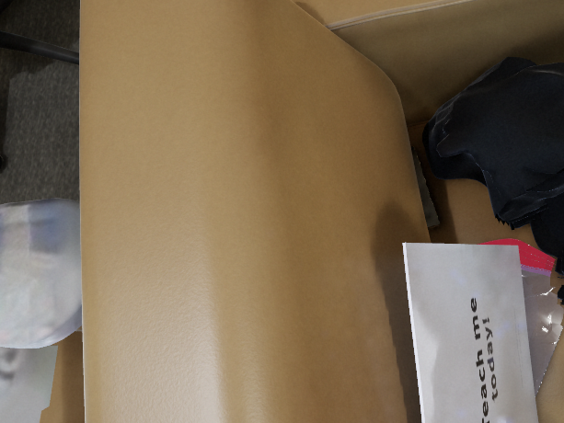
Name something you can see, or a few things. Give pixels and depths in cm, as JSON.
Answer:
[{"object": "plastic bag", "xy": [541, 354], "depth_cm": 63.8}, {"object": "white sign", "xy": [454, 298], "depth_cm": 48.9}]

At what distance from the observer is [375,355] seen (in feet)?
1.359

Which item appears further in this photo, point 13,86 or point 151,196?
point 13,86

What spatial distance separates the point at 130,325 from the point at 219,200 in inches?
3.97

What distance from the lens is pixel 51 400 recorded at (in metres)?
0.729

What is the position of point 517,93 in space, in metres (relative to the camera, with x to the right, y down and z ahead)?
(0.251, -0.126, 0.575)

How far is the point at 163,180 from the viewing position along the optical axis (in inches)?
14.58

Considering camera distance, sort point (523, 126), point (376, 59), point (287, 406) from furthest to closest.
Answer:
point (376, 59) > point (523, 126) > point (287, 406)

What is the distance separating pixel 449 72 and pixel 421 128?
128 mm

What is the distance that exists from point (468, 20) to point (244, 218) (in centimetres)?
35.8

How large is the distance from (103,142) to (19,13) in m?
1.443

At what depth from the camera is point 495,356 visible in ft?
1.807

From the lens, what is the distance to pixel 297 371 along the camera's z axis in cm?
34.4

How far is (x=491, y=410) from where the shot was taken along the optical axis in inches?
20.55

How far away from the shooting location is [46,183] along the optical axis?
1.407 meters

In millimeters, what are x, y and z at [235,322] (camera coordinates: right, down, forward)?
(-30, 70, 339)

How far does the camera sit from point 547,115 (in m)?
0.542

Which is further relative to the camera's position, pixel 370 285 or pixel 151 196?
pixel 370 285
